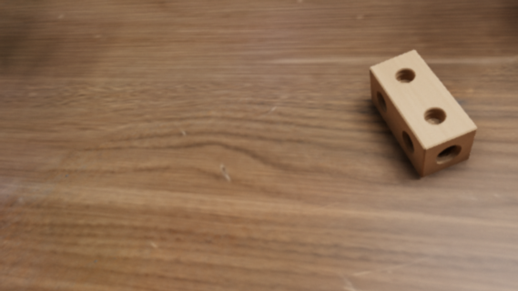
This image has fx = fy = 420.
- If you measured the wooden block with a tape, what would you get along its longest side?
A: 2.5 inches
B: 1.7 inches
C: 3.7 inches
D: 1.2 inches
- A: 2.5 inches
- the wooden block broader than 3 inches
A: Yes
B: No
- B: No
